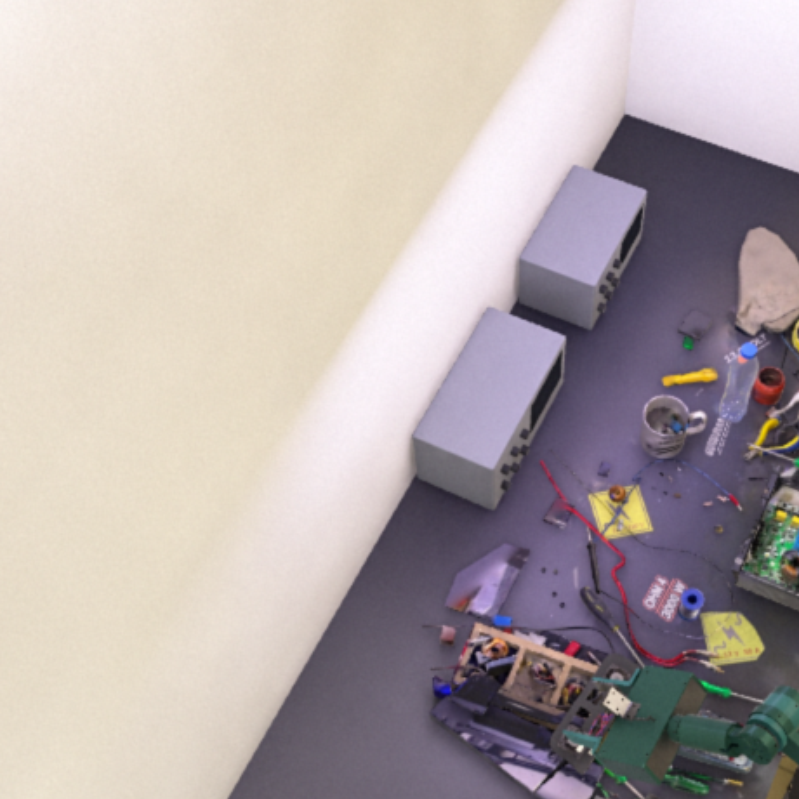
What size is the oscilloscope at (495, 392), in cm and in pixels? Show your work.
Real size ≈ 34.5 cm
Opposite edges: (446, 491), (530, 323)
Size in the image = √((530 − 446)² + (491 − 323)²) = 188 px
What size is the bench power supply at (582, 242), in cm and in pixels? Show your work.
Real size ≈ 29.5 cm
Opposite edges: (548, 314), (613, 179)
Size in the image = √((613 − 548)² + (314 − 179)²) = 150 px
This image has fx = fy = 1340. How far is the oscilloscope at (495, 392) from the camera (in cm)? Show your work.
Distance = focal length × real size ÷ size in the image = 1340 × 34.5 ÷ 188 = 245.9 cm
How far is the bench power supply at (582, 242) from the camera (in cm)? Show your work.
Distance = focal length × real size ÷ size in the image = 1340 × 29.5 ÷ 150 = 263.5 cm
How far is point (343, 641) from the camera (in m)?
2.33
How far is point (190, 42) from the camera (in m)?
1.25
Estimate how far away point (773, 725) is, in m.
1.68
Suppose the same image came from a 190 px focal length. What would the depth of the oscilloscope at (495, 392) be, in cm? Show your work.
Distance = focal length × real size ÷ size in the image = 190 × 34.5 ÷ 188 = 34.9 cm
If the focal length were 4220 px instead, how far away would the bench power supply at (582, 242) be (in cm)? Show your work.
Distance = focal length × real size ÷ size in the image = 4220 × 29.5 ÷ 150 = 829.9 cm
